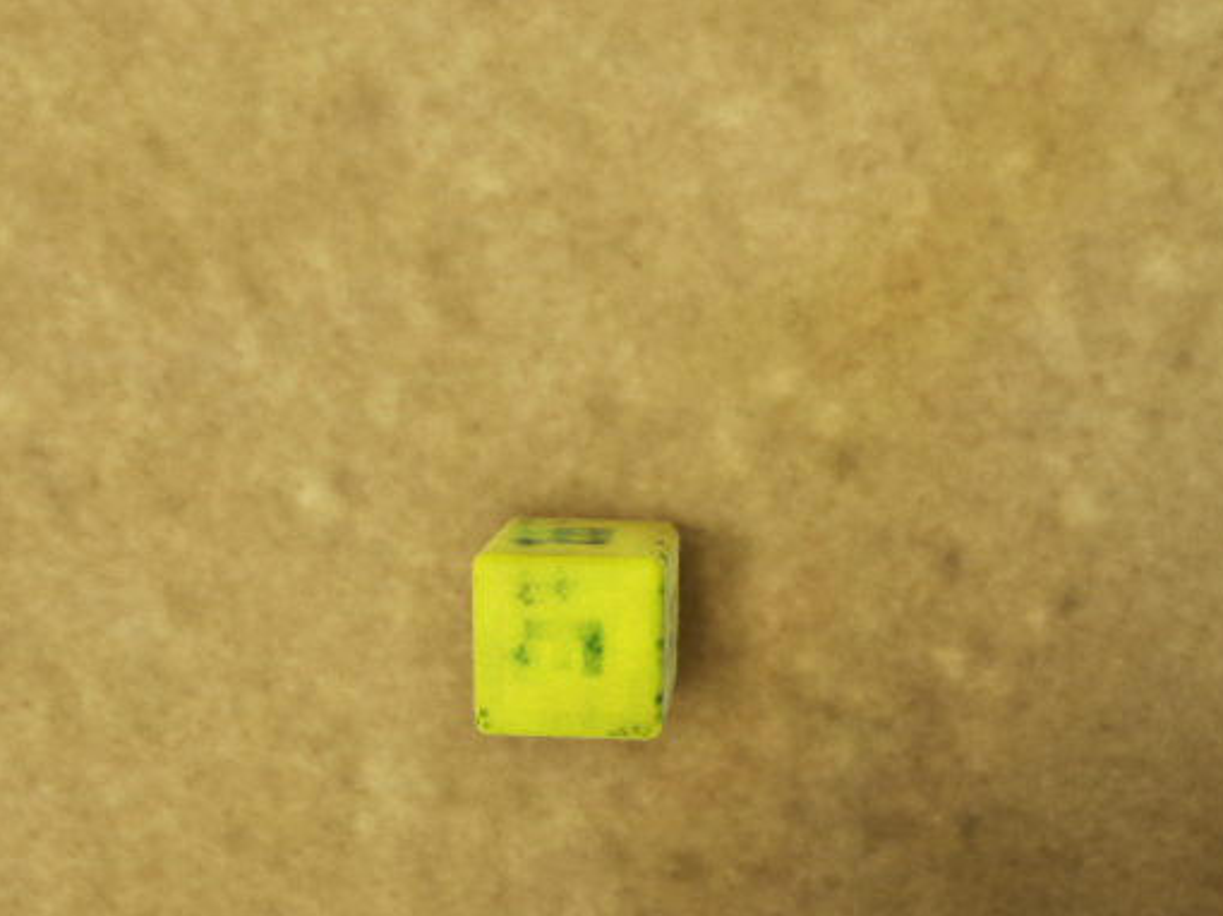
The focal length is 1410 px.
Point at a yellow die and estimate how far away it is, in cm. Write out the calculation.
Pixel: (603, 655)
Endpoints: (472, 624), (675, 631)
Apparent size = √((675 - 472)² + (631 - 624)²) = 203 px
Physical size ≈ 4.1 cm
Distance from the camera = focal length · physical size / apparent size = 1410 · 4.1 / 203 = 28.5 cm
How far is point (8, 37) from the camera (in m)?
0.281
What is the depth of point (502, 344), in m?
0.293
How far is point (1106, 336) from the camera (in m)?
0.292
